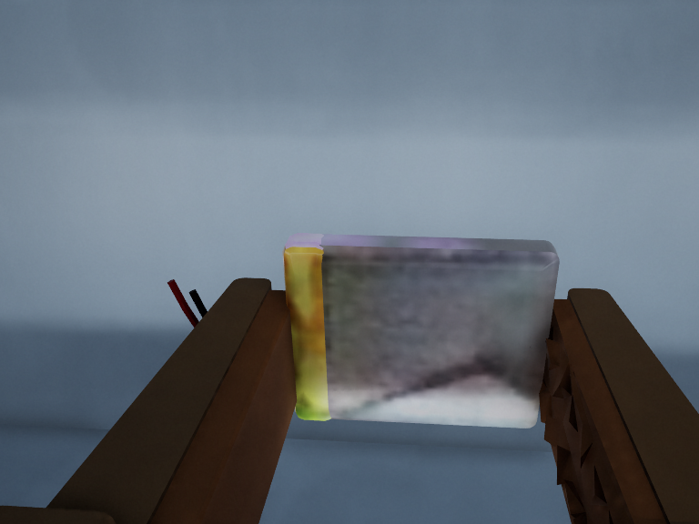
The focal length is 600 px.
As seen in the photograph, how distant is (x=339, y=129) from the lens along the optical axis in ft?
0.390

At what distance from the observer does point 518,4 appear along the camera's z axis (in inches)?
4.15

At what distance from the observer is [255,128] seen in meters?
0.121

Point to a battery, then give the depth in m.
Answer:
[462,355], 0.062 m

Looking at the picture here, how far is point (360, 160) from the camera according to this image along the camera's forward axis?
12.1cm

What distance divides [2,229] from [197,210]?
4.5cm

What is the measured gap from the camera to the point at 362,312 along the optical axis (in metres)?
0.061

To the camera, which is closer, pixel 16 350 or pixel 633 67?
pixel 633 67

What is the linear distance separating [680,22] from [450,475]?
107 millimetres

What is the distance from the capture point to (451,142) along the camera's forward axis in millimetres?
117

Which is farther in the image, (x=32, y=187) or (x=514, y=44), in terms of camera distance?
(x=32, y=187)

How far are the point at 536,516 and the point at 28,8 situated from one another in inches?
5.76

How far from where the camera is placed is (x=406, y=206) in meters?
0.124

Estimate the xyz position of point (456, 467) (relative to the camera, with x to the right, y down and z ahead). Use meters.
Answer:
(0.026, 0.050, 0.144)

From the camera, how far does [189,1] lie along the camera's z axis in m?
0.112

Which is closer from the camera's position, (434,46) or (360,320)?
(360,320)

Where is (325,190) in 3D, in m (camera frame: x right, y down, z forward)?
(-0.005, -0.015, 0.125)

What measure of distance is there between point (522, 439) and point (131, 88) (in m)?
0.120
